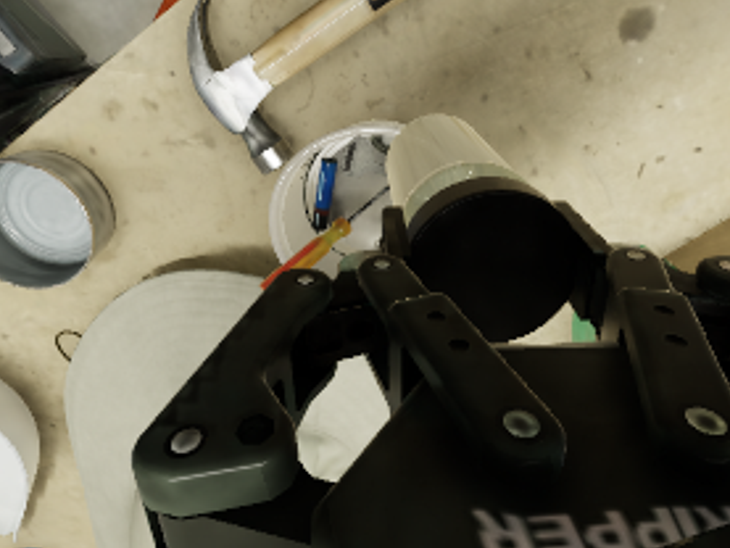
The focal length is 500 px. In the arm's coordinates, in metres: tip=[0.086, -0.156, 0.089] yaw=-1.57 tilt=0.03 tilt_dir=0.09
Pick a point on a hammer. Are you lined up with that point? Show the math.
Hammer: pixel (320, 35)
Going straight down, the gripper lands at: (441, 169)
Gap right in the image: about -0.060 m
Gap up in the image: about 0.058 m
Image right, in the arm's axes = (cos(yaw), sin(yaw)) = (cos(-1.57), sin(-1.57)) = (0.001, -1.000)
Image up, in the arm's axes = (-sin(yaw), cos(yaw)) = (1.000, 0.001)
Move = gap right * image right + gap up * image up = -0.060 * (0.001, -1.000) + 0.058 * (1.000, 0.001) = (0.058, 0.060) m
New position = tip + move = (0.086, -0.156) + (0.058, 0.060) = (0.144, -0.096) m
Distance to move = sqrt(0.058^2 + 0.060^2) = 0.083 m
Lined up (within 0.02 m)? 0.083 >= 0.02, so no
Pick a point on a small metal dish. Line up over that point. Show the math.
Small metal dish: pixel (6, 219)
Going straight down, the gripper lands at: (441, 169)
Gap right in the image: about -0.281 m
Gap up in the image: about -0.055 m
Image right, in the arm's axes = (cos(yaw), sin(yaw)) = (cos(-1.57), sin(-1.57)) = (0.001, -1.000)
Image up, in the arm's axes = (-sin(yaw), cos(yaw)) = (1.000, 0.001)
Move = gap right * image right + gap up * image up = -0.281 * (0.001, -1.000) + (-0.055) * (1.000, 0.001) = (-0.055, 0.281) m
New position = tip + move = (0.086, -0.156) + (-0.055, 0.281) = (0.031, 0.125) m
Distance to move = sqrt((-0.055)^2 + 0.281^2) = 0.286 m
Lined up before moving (within 0.02 m)? 0.286 >= 0.02, so no
